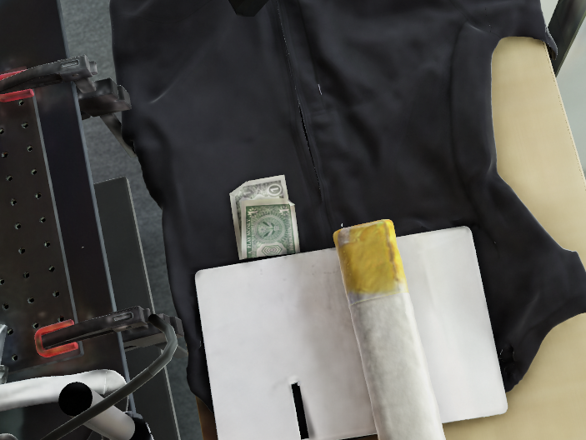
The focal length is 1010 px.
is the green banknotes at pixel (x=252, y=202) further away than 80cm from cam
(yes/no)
yes

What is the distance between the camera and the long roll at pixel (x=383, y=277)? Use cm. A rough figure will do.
101cm

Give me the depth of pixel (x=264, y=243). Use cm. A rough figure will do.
108cm

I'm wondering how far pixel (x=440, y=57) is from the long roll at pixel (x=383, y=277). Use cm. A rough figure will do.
27cm

